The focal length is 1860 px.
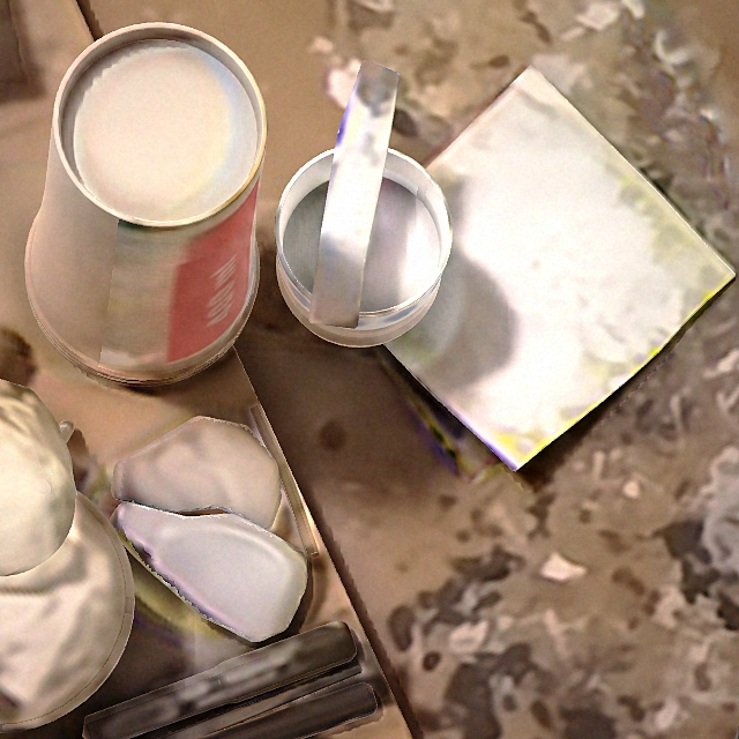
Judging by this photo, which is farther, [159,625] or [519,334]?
[519,334]

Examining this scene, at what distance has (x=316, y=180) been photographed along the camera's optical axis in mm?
708

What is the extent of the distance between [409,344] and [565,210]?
3.41 inches

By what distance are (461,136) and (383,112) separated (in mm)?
93

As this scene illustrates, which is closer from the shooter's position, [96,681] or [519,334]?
[96,681]

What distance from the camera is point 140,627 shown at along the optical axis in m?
0.698

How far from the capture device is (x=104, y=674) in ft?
2.079

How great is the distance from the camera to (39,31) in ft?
2.411

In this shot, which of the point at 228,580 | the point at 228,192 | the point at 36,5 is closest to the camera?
the point at 228,192

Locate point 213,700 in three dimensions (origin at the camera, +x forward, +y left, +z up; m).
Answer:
(0.685, 0.057, -0.121)

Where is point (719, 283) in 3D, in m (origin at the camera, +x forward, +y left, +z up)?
(0.763, -0.143, 0.035)

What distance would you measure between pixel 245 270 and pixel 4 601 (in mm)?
140

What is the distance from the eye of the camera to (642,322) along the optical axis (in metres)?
0.758

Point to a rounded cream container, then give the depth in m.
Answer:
(88, 628), 0.632 m

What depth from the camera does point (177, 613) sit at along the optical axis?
700 millimetres

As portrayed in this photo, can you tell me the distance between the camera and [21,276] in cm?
71.7

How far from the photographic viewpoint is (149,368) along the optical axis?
692mm

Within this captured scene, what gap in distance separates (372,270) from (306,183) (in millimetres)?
42
